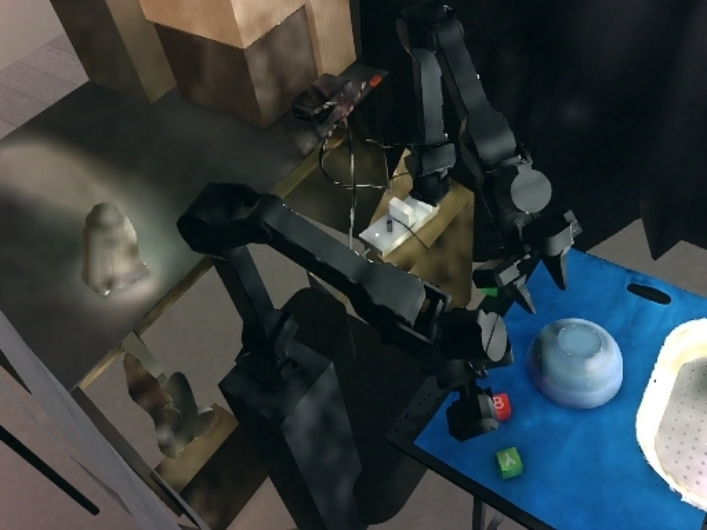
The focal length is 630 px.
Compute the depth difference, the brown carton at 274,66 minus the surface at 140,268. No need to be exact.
9 inches

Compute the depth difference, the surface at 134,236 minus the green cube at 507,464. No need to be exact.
13 inches

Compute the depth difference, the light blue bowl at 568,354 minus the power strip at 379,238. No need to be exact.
-26 inches

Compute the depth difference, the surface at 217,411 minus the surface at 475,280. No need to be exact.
23 inches

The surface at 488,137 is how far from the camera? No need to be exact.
35 inches

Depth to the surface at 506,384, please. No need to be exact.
39 inches

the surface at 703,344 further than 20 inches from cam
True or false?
true

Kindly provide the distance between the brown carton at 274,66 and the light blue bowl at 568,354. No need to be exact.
37 inches

